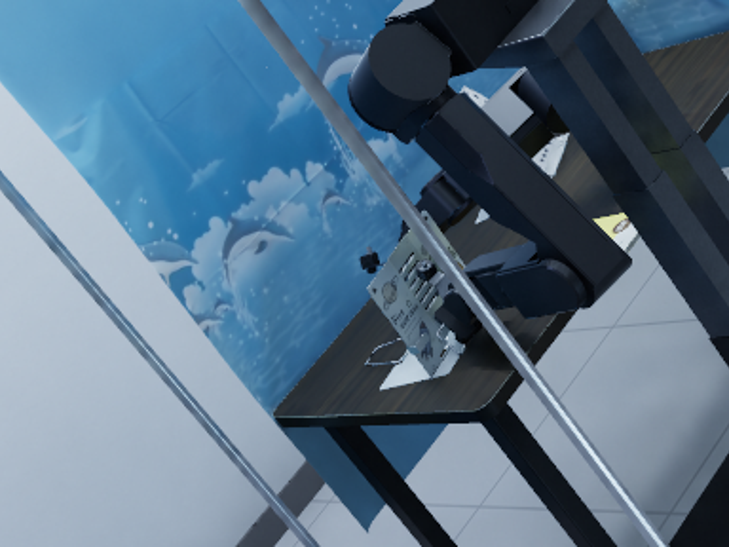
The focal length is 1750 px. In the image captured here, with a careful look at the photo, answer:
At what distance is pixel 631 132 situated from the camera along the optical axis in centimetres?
250.5

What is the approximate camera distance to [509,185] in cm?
238.7

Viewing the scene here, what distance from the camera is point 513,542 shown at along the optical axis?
375.8cm

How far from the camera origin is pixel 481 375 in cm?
272.2

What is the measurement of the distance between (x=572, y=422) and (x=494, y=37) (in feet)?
1.84

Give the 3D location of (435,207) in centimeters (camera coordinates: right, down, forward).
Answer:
(11.9, -10.9, 292.0)

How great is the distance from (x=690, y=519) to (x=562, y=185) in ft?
2.06

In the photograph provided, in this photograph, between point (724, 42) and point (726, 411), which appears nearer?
point (724, 42)

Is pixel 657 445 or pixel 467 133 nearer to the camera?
pixel 467 133

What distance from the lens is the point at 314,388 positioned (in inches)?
121.55

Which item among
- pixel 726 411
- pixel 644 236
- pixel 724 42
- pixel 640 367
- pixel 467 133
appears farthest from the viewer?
pixel 640 367

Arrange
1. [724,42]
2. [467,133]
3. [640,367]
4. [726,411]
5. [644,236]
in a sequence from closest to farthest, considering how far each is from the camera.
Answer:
1. [467,133]
2. [644,236]
3. [724,42]
4. [726,411]
5. [640,367]

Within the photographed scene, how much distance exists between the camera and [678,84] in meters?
3.16

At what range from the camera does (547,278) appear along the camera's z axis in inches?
94.45

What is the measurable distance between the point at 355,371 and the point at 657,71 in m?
0.82

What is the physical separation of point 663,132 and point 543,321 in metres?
0.37

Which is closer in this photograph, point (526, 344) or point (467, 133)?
point (467, 133)

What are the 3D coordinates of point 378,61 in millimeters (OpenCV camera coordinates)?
(20, -290, 2401)

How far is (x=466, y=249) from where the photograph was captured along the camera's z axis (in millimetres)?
3162

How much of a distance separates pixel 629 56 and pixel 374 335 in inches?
32.00

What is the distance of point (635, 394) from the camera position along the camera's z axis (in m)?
3.94

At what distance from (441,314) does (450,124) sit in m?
0.46

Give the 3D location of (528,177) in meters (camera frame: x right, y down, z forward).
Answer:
(0.225, -0.131, 2.399)
